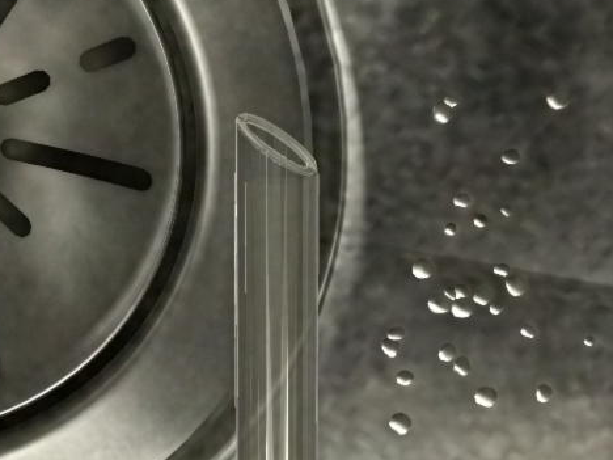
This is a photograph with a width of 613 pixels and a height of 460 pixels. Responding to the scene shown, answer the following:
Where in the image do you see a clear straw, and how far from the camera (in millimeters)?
[261, 380], 177 millimeters

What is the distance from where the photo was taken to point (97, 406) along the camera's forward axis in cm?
19.4

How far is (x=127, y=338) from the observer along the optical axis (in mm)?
198

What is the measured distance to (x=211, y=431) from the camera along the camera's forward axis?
194mm

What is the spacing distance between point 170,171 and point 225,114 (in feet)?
0.039

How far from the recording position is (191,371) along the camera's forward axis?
0.634 feet

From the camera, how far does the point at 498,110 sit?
0.596 feet

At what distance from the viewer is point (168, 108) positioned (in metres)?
0.192

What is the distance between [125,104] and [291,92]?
0.025 metres

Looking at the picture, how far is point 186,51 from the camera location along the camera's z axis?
0.614ft

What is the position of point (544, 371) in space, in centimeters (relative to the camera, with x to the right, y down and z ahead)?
(3.1, 1.8, 18.8)

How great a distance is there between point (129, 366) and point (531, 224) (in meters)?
0.056

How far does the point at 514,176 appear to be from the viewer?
18.3 centimetres

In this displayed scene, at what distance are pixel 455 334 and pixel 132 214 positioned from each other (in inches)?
1.84

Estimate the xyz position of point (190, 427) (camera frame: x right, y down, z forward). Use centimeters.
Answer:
(-1.6, 2.7, 19.4)
